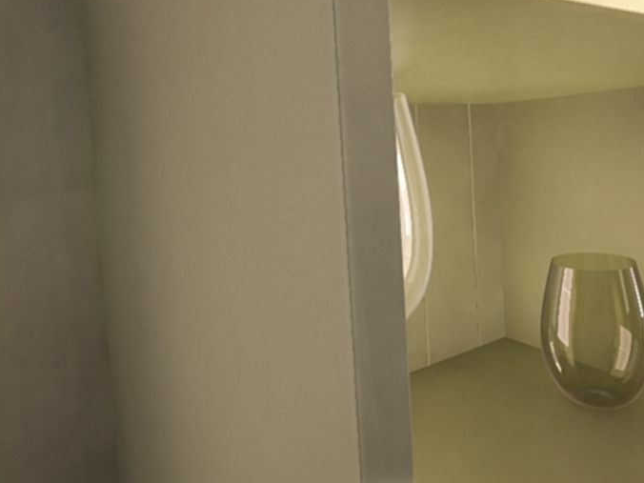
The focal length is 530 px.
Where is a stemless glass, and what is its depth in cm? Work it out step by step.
Position in the image: (601, 304)
Edges: (597, 252), (597, 408)
Span in the image = 408 - 252 = 156 px
Actual span ≈ 11.6 cm
Depth = focal length × actual span / span in the image = 530 × 11.6 / 156 = 39.4 cm
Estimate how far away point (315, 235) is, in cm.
10.0
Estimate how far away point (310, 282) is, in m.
0.103
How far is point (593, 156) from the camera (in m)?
0.444
